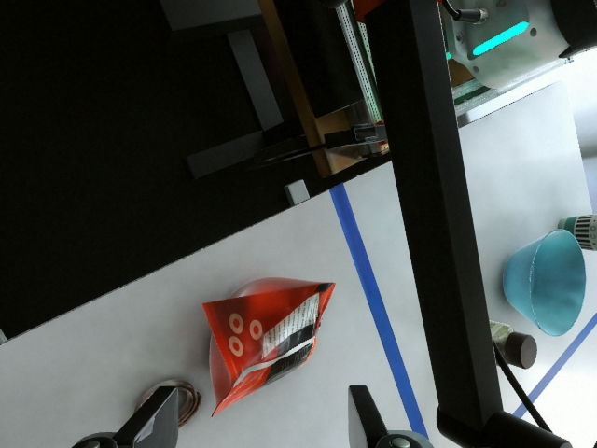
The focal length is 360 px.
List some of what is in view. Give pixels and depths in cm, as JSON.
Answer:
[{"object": "light blue bowl", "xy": [554, 281], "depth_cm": 64.8}]

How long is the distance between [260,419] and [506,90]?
57.1 cm

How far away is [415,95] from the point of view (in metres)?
0.145

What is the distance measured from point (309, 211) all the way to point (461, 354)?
279 mm

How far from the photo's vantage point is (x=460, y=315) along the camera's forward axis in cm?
15.8

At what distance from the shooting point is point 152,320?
339 millimetres

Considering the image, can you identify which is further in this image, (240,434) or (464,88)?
(464,88)

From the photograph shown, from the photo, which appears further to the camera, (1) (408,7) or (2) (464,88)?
(2) (464,88)

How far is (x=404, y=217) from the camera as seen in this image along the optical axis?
0.169m

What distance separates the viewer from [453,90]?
0.490 meters

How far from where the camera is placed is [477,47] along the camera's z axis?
0.462 meters

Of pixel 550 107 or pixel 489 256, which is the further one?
pixel 550 107

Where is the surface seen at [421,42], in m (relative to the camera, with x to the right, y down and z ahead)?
(0.048, -0.071, 0.141)

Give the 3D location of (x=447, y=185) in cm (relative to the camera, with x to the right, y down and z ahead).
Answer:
(6.2, -1.6, 15.0)

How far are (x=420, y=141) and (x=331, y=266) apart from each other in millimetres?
304

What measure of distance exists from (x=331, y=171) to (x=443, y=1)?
0.230 meters

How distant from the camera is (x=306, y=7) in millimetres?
364

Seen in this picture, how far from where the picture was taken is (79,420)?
310mm
